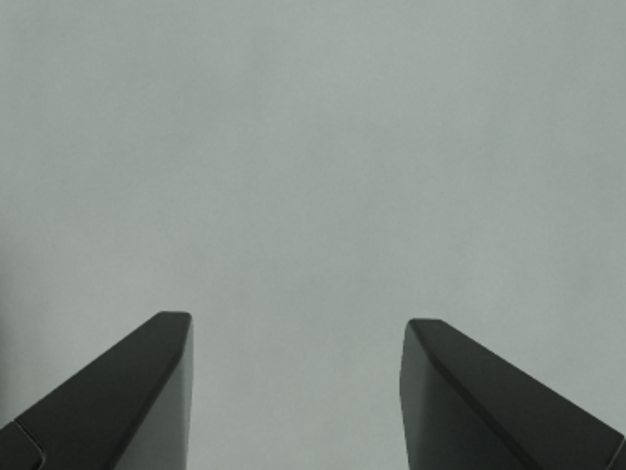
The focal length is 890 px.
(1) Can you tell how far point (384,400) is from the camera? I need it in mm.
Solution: 268 mm
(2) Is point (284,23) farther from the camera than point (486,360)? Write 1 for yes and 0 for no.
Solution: 1
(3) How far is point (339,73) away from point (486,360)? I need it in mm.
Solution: 200 mm
